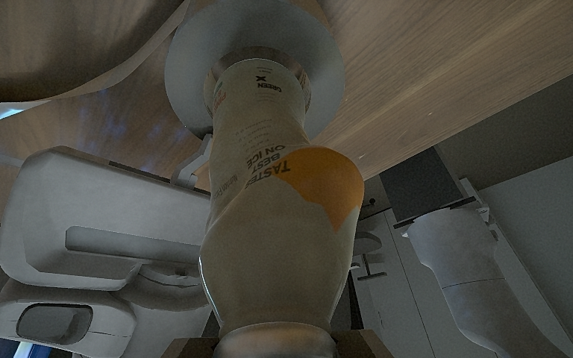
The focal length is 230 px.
What depth does the camera see the bottle at pixel column 298, row 209 at? Tell me briefly.
Close to 7.8 cm.
Could you estimate how far the surface at column 462, row 323 is from the camera? Tell me briefly.
Roughly 41.7 cm.
please estimate depth for the surface at column 370, row 336
Tell me briefly.
7.1 cm, roughly.
Is it the case that the surface at column 8, row 252 is closer to the camera than the surface at column 94, row 239? Return a boolean.
true
If I'm looking through this camera, how far away is the surface at column 521, row 25? Tell me briefly.
Somewhere near 19.0 cm.
What's the camera's distance to the surface at column 548, row 345? Tell me briefly.
35.3 cm, roughly.
Depth reading at the surface at column 134, row 233? Tell me briefly.
Around 15.5 cm.
Tell me how far it is between the bottle at pixel column 298, row 209 and the surface at column 8, row 252. Tell me briefly.
~15.6 cm
